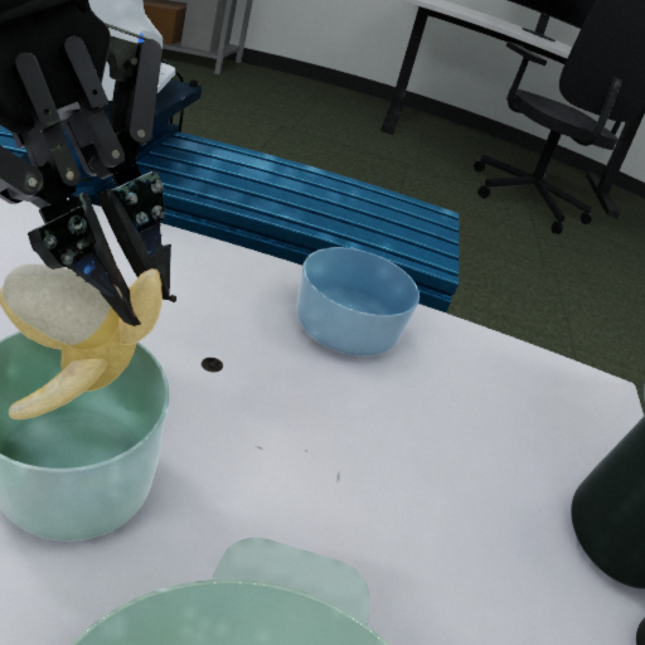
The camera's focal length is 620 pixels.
Measured from the camera, the farther of the surface at x=22, y=615 and the surface at x=30, y=135 is the surface at x=22, y=615.
The depth of the plush banana at x=87, y=338 is 30.6 cm.
Along the camera's viewing axis, the surface at x=336, y=568 is 28.2 cm out.
Relative to the camera, the surface at x=227, y=299 sits at a depth of 60.6 cm.
